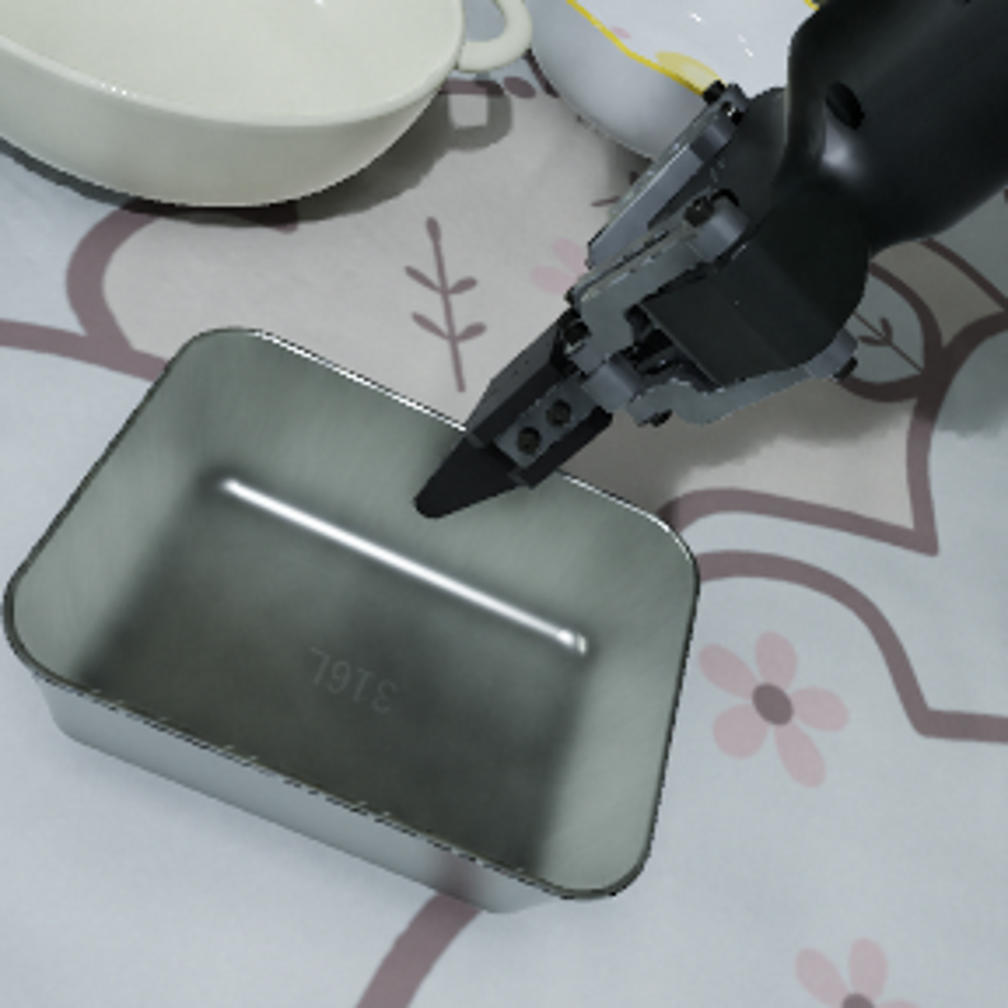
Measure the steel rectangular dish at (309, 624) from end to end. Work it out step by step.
True span ~ 13.5 cm
Edges: (70, 495), (671, 744)
Span in the image = sqrt((671 - 70)**2 + (744 - 495)**2) = 651 px
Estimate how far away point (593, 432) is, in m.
0.26
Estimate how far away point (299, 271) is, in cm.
35.5
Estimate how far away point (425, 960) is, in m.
0.25
